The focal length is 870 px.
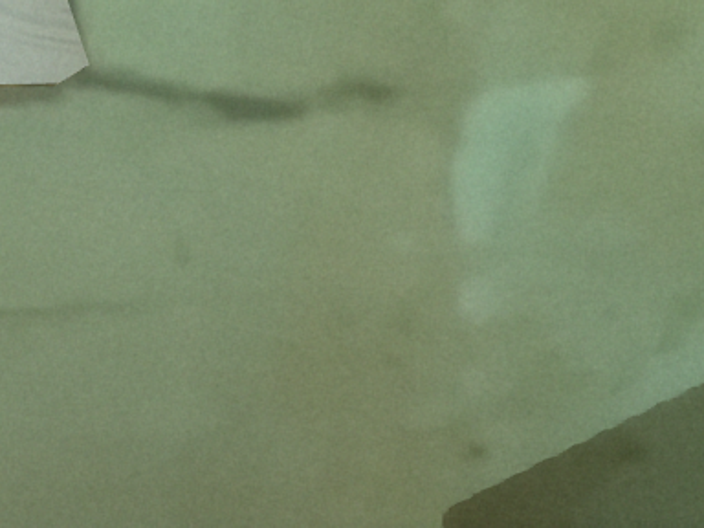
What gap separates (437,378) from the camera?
0.108 metres

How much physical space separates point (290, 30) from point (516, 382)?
0.165ft

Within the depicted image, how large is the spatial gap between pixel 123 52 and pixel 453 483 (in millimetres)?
67

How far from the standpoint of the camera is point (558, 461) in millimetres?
113

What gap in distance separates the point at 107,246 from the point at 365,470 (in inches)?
1.72

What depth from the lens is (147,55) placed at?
9.1 cm

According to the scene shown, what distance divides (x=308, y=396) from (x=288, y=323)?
0.034 feet

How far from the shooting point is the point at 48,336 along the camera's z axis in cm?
10.4

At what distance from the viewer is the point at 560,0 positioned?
0.090m

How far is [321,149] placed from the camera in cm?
9.6

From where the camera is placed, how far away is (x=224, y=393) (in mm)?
108

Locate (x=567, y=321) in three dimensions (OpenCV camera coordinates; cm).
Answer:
(2.6, 0.7, 10.5)

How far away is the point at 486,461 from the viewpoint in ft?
0.371

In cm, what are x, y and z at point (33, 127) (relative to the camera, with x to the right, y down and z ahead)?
(-3.5, -1.5, 9.4)

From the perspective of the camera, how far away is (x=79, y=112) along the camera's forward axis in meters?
0.093

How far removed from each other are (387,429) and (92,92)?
0.054m

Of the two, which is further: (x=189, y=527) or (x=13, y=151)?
(x=189, y=527)

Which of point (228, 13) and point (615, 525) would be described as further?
point (615, 525)

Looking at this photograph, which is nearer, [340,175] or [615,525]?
[340,175]

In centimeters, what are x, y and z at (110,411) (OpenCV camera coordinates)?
(-3.0, 1.8, 10.9)

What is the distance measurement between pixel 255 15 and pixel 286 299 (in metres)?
0.033
